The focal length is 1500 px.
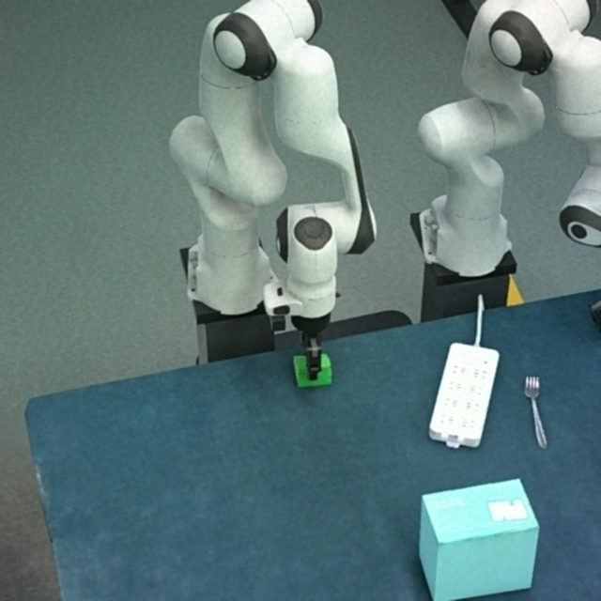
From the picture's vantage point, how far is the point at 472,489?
247.4cm

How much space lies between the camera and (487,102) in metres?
2.772

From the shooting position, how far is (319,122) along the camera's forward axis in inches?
100.79

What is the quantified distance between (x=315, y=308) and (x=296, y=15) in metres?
0.529

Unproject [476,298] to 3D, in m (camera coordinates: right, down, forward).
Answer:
(0.366, -0.005, 3.112)

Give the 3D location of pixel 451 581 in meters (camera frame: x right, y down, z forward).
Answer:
(0.249, 0.466, 2.476)

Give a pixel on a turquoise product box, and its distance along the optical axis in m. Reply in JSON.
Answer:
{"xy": [496, 522], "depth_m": 2.425}

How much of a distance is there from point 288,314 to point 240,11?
1.839 feet

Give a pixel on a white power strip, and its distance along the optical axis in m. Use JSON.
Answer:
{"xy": [462, 407], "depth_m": 2.795}

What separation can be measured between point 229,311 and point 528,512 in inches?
31.99

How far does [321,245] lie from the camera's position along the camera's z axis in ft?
8.613

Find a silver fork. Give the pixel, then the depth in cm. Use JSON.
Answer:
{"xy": [542, 438], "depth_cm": 277.1}

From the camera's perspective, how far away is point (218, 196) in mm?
2848

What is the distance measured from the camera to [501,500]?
245.8 centimetres

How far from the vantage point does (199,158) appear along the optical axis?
2773 millimetres

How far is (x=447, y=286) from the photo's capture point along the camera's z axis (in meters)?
3.074

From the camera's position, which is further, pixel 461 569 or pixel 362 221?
pixel 362 221

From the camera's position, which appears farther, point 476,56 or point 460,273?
point 460,273

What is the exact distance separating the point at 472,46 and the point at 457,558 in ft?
3.013

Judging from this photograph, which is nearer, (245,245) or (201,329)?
(245,245)
